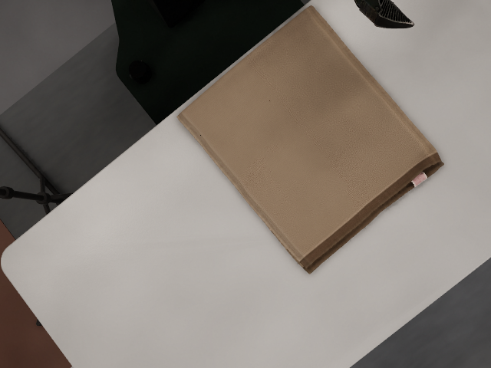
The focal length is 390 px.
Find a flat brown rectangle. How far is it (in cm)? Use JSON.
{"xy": [327, 133], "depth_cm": 73.3}
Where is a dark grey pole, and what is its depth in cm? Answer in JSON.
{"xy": [46, 198], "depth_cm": 140.2}
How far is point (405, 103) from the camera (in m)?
0.736
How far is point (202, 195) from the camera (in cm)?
75.2
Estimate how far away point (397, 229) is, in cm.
72.8
